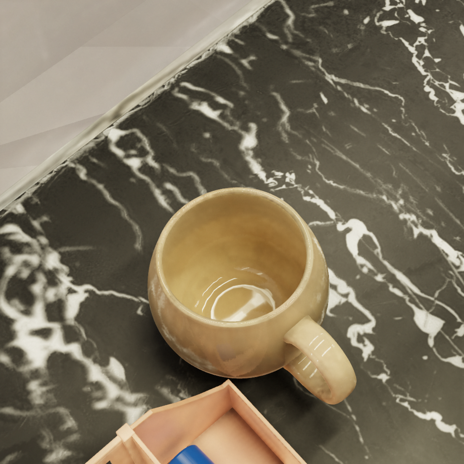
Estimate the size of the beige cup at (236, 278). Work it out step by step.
Real size ~ 10.6 cm
Opposite edges: (213, 190), (261, 375)
Apparent size = sqrt((261 - 213)**2 + (375 - 190)**2) = 191 px
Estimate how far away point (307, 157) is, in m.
0.621
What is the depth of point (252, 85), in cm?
65.2
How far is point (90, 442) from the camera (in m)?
0.538
